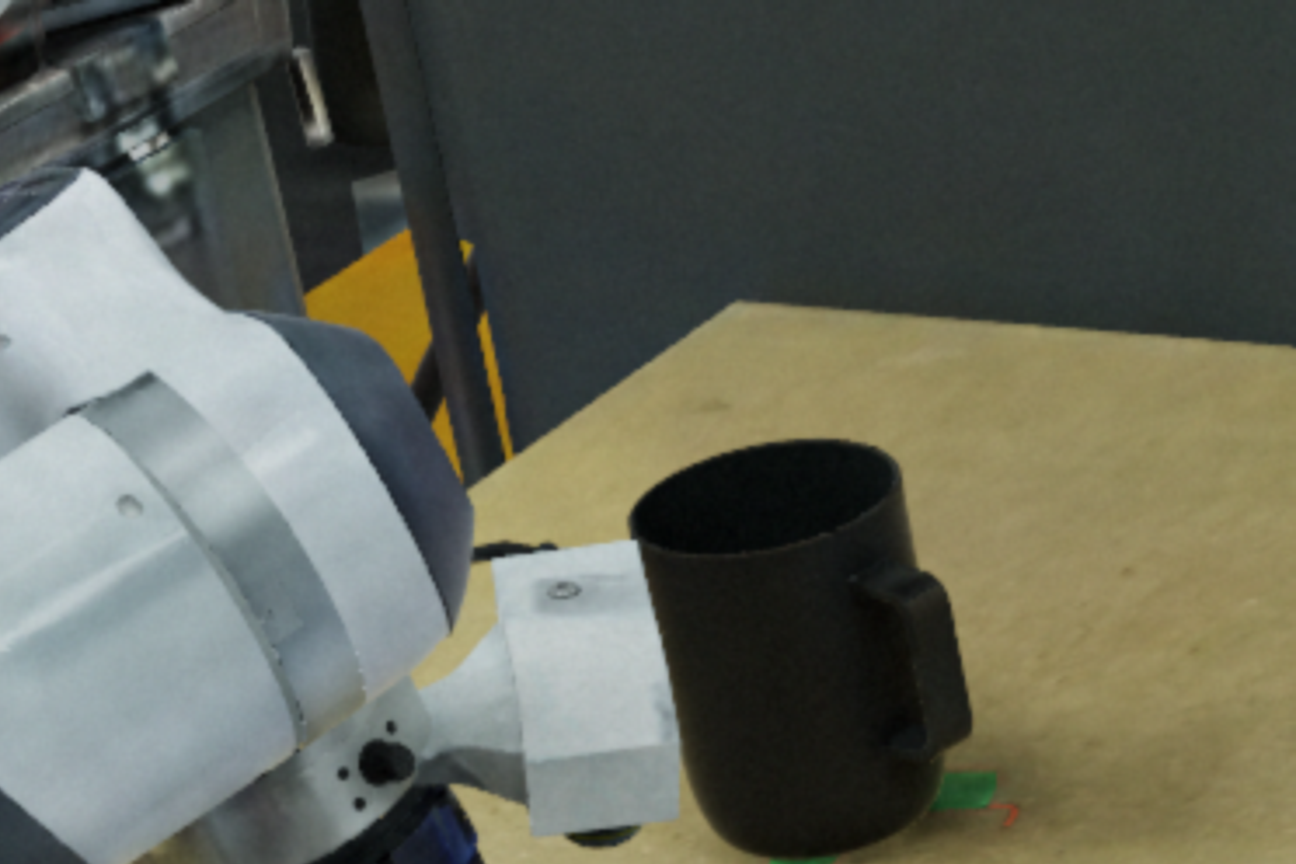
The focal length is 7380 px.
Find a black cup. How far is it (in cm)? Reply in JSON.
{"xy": [848, 632], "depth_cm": 216.7}
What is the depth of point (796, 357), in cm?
256.9
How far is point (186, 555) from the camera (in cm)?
170.0
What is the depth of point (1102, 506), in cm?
239.5
